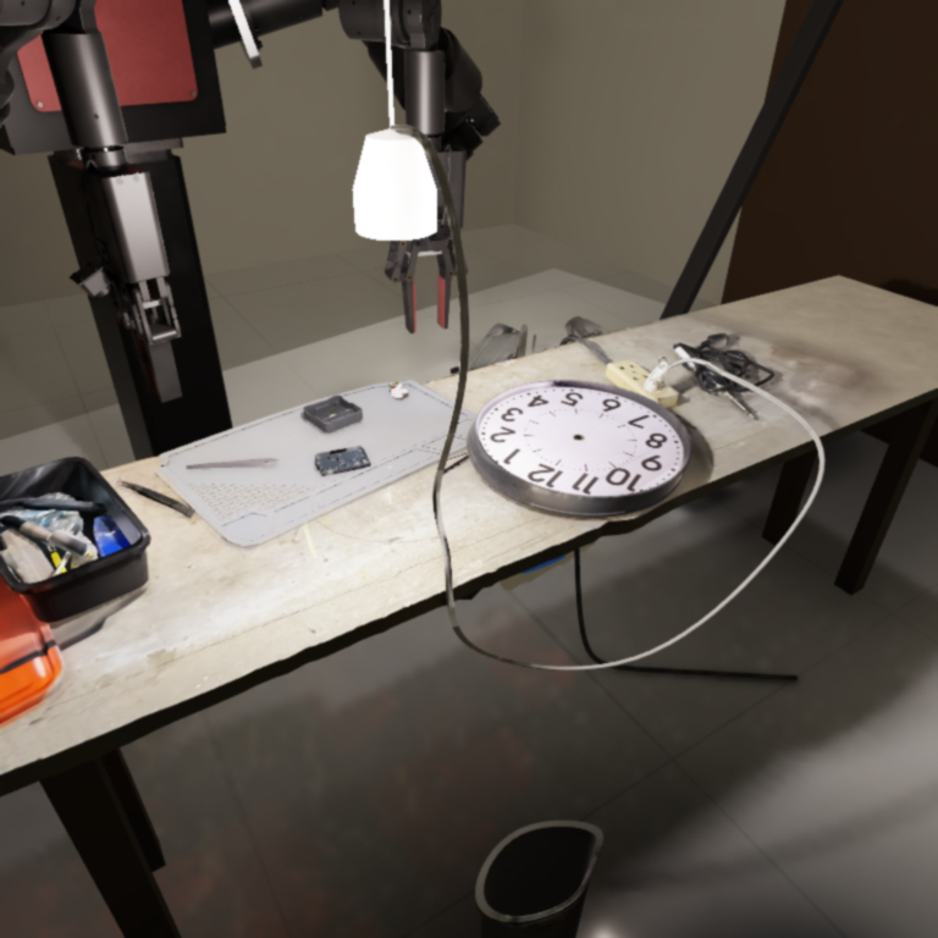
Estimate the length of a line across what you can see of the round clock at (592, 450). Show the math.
Actual span ≈ 24.8 cm
Opposite edges: (469, 430), (687, 466)
Span in pixels = √((687 - 469)² + (466 - 430)²) = 221 px
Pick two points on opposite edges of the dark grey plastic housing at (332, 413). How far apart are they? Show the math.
Actual span ≈ 6.2 cm
Opposite edges: (310, 422), (356, 405)
Span in pixels = √((356 - 310)² + (422 - 405)²) = 49 px
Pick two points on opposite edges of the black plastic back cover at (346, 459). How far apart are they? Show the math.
Actual span ≈ 6.1 cm
Opposite edges: (316, 465), (367, 455)
Span in pixels = √((367 - 316)² + (465 - 455)²) = 52 px
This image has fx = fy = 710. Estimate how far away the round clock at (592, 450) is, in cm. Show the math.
Depth = focal length × actual span / span in pixels = 710 × 24.8 / 221 = 79.7 cm
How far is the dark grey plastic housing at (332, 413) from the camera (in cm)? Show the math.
Depth = focal length × actual span / span in pixels = 710 × 6.2 / 49 = 89.8 cm
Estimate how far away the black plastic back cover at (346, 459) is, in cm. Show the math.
Depth = focal length × actual span / span in pixels = 710 × 6.1 / 52 = 83.3 cm
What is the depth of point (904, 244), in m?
1.744
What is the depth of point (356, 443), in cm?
86.0
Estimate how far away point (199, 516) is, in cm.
74.0
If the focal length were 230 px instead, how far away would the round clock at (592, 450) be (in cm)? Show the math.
Depth = focal length × actual span / span in pixels = 230 × 24.8 / 221 = 25.8 cm
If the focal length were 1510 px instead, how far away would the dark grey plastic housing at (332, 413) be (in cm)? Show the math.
Depth = focal length × actual span / span in pixels = 1510 × 6.2 / 49 = 191.1 cm
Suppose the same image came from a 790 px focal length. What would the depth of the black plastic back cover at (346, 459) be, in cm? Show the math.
Depth = focal length × actual span / span in pixels = 790 × 6.1 / 52 = 92.7 cm
